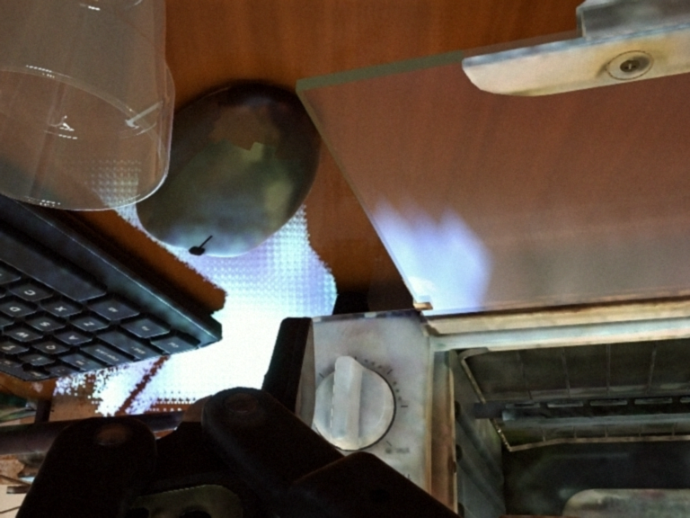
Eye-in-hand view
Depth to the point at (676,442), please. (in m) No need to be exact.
0.48 m
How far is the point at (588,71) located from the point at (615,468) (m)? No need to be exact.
0.38 m
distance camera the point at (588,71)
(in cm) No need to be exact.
17 cm
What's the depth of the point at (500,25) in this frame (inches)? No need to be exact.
8 in
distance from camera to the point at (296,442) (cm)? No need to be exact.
10 cm
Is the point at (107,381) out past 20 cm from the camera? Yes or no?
yes
